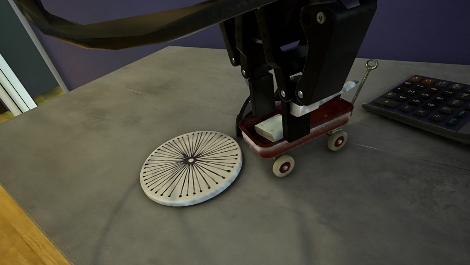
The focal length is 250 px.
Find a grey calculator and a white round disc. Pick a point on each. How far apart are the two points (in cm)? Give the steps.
Grey calculator: at (441, 117), depth ≈ 23.5 cm
White round disc: at (197, 168), depth ≈ 24.2 cm
Offset across the image ≈ 23.5 cm
Depth offset = 24.2 - 23.5 = 0.7 cm
Total distance = sqrt(offset across the image^2 + depth offset^2) = sqrt(23.5^2 + 0.7^2) = 23.5 cm
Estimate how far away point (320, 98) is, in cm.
14.9
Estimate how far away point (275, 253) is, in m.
0.171
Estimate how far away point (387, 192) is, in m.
0.196
